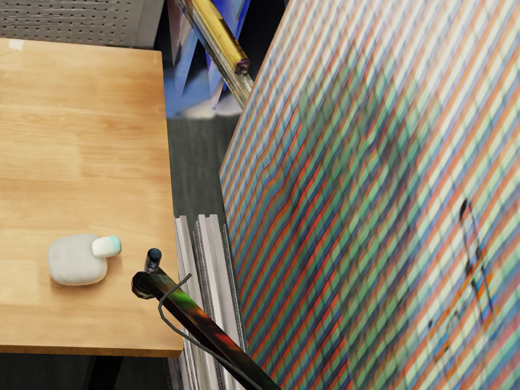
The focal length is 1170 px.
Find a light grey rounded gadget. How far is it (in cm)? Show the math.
Pixel: (92, 252)
Edges: (84, 233), (84, 284)
Size in pixels = 284 − 233 = 51 px
Real size ≈ 7.5 cm
Depth = focal length × real size / size in pixels = 1170 × 7.5 / 51 = 172.1 cm
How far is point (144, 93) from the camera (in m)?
2.02
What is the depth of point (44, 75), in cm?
199.7
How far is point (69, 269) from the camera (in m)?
1.69
